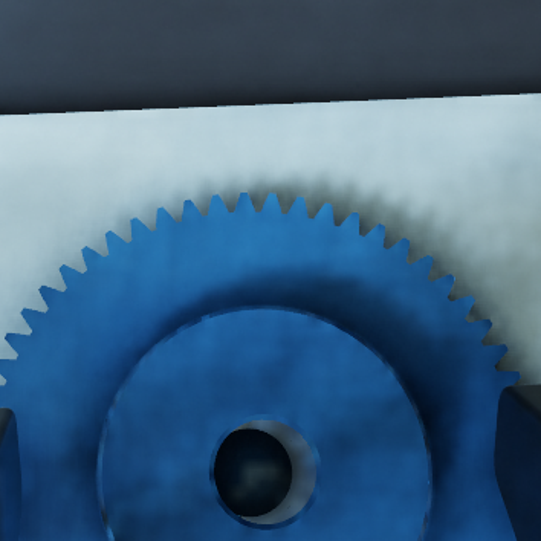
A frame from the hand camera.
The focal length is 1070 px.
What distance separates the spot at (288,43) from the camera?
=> 14.5cm
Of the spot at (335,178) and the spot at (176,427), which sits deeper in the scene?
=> the spot at (335,178)
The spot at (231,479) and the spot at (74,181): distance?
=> 4.1cm
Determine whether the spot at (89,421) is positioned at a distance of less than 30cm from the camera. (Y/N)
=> Y
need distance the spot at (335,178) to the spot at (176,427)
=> 4.3cm
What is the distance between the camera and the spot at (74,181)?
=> 13.1cm
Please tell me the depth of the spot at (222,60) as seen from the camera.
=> 14.3cm
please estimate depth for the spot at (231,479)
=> 12.6cm
